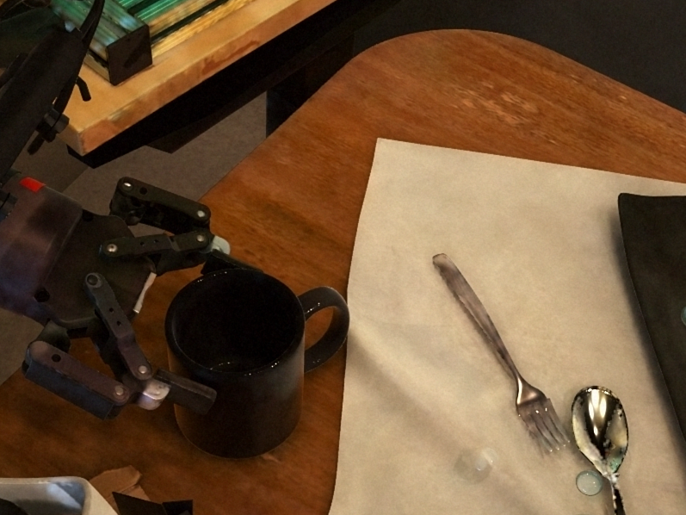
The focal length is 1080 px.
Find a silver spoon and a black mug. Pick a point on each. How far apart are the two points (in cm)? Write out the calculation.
Silver spoon: at (590, 437), depth ≈ 73.0 cm
Black mug: at (258, 344), depth ≈ 72.1 cm
Offset in the image plane ≈ 23.1 cm
Depth offset = 73.0 - 72.1 = 0.9 cm
Straight-line distance = sqrt(offset in the image plane^2 + depth offset^2) = sqrt(23.1^2 + 0.9^2) = 23.1 cm
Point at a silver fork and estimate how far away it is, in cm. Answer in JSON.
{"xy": [537, 400], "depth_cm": 74.2}
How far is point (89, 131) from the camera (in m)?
0.801
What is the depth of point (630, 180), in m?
0.884
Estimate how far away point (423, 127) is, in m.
0.896
